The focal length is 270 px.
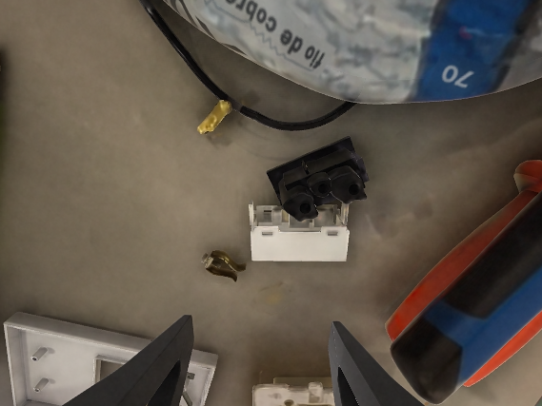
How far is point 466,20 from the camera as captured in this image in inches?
3.04

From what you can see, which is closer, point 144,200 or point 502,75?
point 502,75

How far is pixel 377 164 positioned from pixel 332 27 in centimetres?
6.5

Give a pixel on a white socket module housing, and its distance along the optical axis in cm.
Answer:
(309,242), 11.6 cm

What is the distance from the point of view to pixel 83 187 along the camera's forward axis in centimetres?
13.0

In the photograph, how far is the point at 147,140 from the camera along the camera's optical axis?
0.120 meters

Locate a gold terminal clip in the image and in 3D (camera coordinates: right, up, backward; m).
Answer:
(211, 118), at (-0.024, 0.034, -0.107)

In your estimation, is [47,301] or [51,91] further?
[47,301]

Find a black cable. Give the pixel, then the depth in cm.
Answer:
(189, 58), 10.4 cm

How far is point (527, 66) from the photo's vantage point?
0.077 m

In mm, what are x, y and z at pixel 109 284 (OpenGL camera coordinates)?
(-92, -47, -152)

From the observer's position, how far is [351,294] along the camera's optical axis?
15.0 cm

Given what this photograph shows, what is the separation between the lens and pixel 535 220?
0.090 metres

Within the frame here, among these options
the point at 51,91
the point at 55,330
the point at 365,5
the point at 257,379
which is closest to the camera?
the point at 365,5

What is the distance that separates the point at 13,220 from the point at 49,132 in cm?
5.5

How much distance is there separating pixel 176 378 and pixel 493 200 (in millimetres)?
155

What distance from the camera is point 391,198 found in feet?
0.420

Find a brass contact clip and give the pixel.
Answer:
(209, 264)

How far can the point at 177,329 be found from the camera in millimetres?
88

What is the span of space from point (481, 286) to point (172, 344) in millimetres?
103

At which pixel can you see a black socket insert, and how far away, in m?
[343, 175], 0.097 m

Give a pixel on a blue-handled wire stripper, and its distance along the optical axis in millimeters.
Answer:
(518, 281), 83 millimeters

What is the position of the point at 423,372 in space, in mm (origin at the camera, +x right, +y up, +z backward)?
(50, -55, -87)
